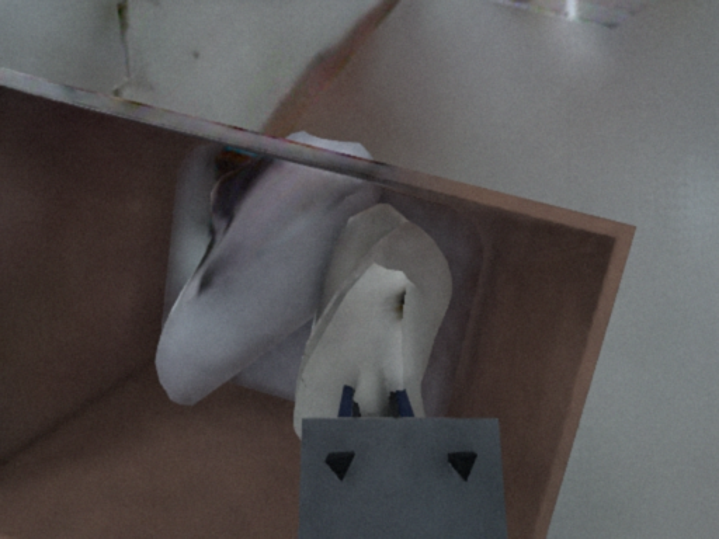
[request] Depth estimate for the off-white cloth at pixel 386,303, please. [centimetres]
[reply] around 15.6 cm
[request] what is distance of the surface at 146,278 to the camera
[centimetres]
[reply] around 33.9 cm
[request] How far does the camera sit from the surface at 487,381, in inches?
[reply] around 10.8 in
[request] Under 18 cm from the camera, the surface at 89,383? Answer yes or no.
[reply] no
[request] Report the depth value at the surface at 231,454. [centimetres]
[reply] around 28.0 cm
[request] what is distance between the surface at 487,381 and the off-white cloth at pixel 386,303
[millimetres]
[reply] around 150 mm
